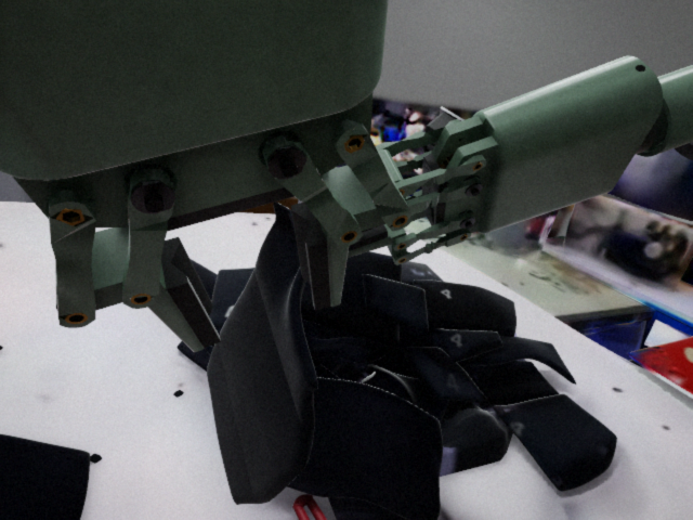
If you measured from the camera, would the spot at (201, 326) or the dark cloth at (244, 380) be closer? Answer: The spot at (201, 326).
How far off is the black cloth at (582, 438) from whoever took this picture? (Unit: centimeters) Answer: 67.5cm.
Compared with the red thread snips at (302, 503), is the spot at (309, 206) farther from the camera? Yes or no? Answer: No.
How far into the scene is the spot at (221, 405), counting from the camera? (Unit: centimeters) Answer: 38.7cm.
